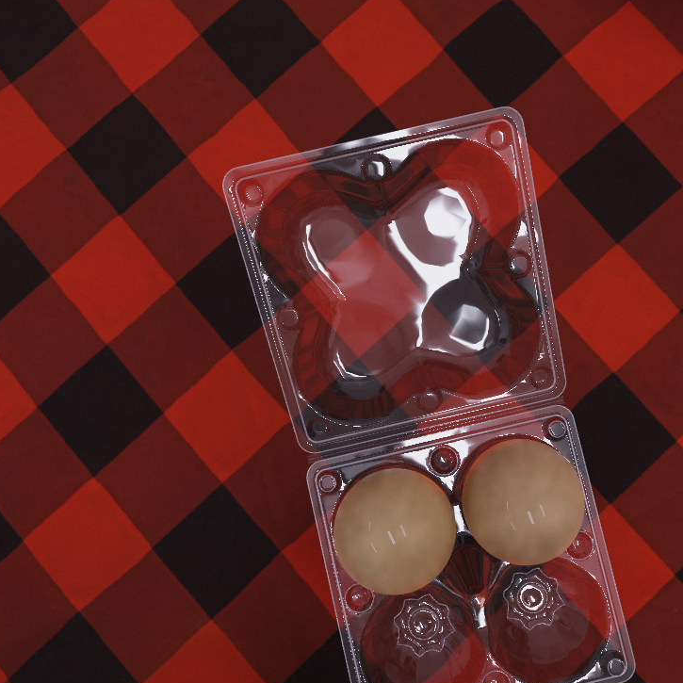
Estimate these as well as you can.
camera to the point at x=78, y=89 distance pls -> It's 11.2 inches away.
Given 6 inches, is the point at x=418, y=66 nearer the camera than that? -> Nope.
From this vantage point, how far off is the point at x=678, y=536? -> Maybe 8.5 inches.
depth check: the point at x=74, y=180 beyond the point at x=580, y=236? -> Yep.
